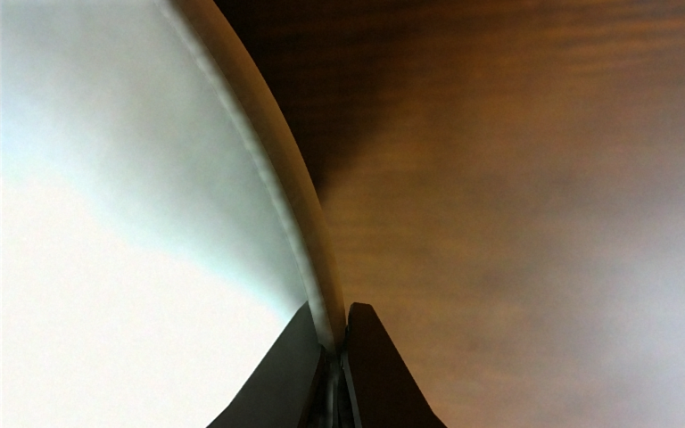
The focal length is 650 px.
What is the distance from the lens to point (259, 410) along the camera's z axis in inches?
2.69

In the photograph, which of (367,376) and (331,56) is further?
(331,56)

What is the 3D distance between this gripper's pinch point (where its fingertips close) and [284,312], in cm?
1.2

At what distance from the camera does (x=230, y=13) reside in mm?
112

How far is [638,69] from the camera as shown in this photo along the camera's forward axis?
0.320 ft

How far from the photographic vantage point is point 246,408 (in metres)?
0.07

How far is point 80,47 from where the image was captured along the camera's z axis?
0.11 m

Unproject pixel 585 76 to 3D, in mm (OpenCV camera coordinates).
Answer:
(37, -21, 100)

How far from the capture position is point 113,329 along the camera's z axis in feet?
0.44

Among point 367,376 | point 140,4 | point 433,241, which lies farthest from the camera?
point 433,241

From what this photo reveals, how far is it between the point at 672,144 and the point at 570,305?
0.118 ft

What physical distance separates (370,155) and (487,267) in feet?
0.10

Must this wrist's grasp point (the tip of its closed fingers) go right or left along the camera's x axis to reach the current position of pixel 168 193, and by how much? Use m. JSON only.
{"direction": "left", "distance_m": 0.030}

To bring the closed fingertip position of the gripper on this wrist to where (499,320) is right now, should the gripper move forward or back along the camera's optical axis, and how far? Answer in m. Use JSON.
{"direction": "forward", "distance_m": 0.024}

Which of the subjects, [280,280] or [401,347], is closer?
[280,280]

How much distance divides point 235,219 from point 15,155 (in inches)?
1.90

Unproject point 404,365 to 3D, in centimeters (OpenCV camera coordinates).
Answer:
(0.8, 1.8, 8.0)

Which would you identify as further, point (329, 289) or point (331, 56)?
point (331, 56)

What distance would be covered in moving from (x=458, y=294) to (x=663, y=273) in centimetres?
3.7

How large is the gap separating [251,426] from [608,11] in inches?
2.97

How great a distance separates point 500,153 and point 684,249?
0.04 m

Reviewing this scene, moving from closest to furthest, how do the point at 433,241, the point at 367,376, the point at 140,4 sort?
the point at 367,376 → the point at 140,4 → the point at 433,241

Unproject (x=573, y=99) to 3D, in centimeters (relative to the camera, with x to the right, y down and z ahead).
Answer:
(3.6, -1.8, 10.3)

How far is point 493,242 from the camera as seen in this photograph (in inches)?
4.74

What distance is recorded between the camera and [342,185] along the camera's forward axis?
0.405 feet

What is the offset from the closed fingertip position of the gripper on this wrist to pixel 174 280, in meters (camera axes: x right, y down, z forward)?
(-0.031, -0.007, 0.015)

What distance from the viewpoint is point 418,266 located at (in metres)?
0.13
